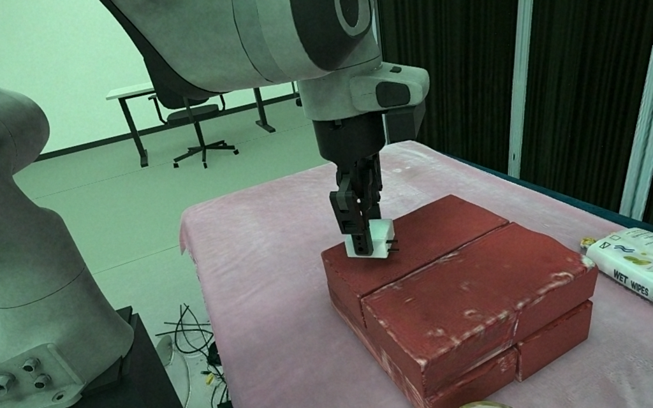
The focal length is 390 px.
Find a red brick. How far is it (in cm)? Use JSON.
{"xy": [507, 268], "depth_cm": 44.2}
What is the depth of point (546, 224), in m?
0.70
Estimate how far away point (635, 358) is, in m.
0.44
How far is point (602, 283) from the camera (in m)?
0.55
